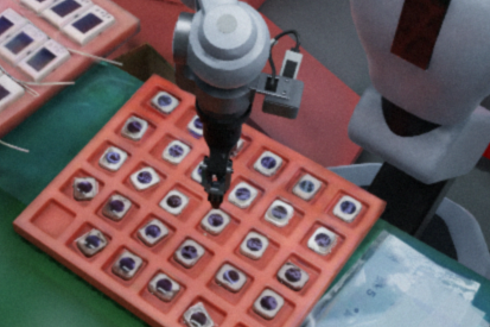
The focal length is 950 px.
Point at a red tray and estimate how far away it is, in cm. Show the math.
Pixel: (56, 219)
Opposite edges: (90, 140), (319, 299)
Span in the image = sqrt((319 - 90)^2 + (299 - 140)^2) = 279 px
Actual span ≈ 47.0 cm
Depth = focal length * actual span / span in the image = 950 * 47.0 / 279 = 160.0 cm
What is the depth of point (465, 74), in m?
1.31
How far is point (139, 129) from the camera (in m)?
1.63
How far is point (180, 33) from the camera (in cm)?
102.9
